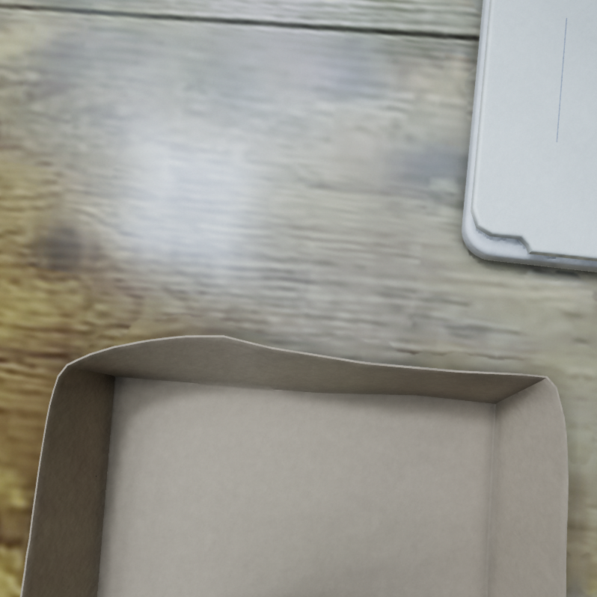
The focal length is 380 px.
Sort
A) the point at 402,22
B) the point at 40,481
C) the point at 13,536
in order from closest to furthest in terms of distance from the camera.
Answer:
the point at 40,481 < the point at 13,536 < the point at 402,22

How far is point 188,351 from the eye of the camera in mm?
134

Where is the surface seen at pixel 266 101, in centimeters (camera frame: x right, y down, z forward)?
(-1.2, -8.1, 18.6)

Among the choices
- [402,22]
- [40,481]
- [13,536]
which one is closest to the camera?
[40,481]

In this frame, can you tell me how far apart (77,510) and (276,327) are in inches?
3.86

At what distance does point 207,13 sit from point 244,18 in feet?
0.055

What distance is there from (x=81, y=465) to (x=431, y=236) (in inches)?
6.33

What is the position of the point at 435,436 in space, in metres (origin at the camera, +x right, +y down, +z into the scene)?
(0.054, 0.055, 0.136)

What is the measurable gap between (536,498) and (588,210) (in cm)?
10.9

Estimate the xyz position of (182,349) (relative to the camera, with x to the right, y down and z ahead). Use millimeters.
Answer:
(-39, 20, 133)

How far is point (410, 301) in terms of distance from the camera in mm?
154

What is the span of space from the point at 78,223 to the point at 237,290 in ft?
0.246

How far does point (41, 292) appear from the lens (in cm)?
17.0

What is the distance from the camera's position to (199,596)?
12.7 cm

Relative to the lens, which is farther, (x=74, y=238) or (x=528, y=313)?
(x=74, y=238)

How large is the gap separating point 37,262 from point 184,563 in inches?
5.41

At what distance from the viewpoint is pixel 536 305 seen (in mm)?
149

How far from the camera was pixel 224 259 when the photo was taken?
167mm

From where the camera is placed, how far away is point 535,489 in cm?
11.3

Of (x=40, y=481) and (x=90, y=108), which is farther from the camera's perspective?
(x=90, y=108)

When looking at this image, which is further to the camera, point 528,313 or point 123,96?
point 123,96

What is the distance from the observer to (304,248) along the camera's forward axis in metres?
0.165

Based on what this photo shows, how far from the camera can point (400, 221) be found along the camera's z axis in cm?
16.5
